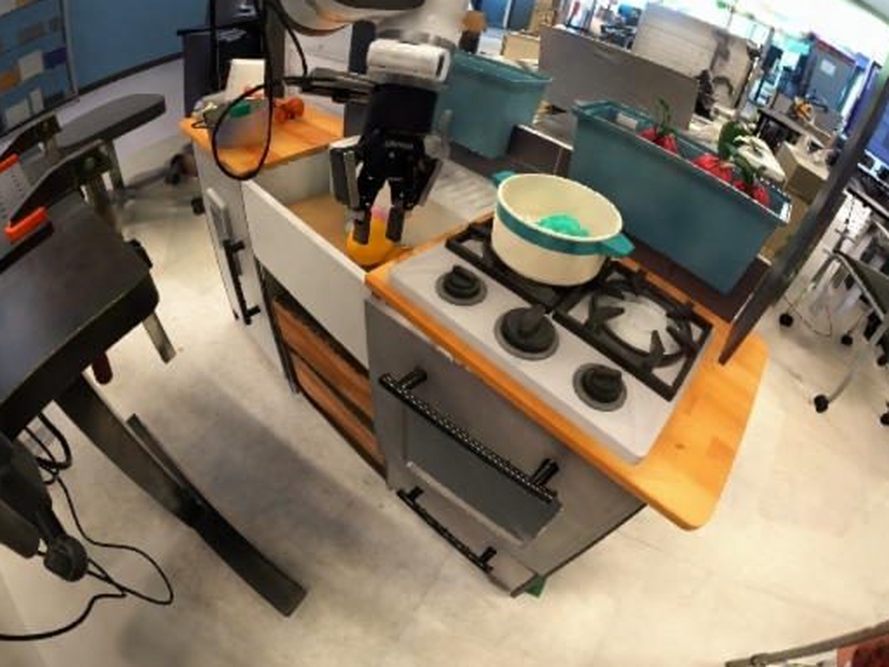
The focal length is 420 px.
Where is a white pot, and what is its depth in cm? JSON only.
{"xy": [520, 198], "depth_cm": 43.4}
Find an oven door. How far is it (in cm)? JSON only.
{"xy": [558, 518], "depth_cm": 43.4}
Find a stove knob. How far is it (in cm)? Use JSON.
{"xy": [528, 329], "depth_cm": 34.9}
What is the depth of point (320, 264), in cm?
47.3
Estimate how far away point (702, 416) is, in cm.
36.9
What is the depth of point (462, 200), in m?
0.544
